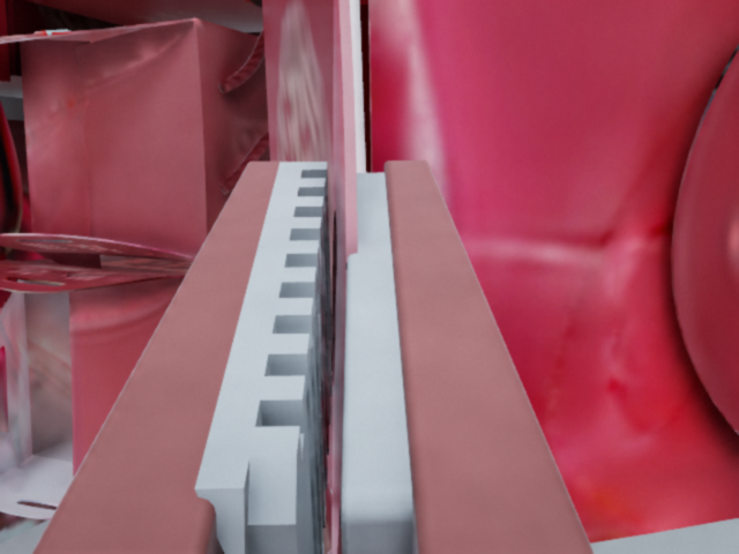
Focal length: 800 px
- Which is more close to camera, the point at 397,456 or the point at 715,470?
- The point at 397,456
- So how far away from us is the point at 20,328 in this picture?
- 13 in
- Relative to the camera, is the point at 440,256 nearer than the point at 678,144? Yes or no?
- Yes
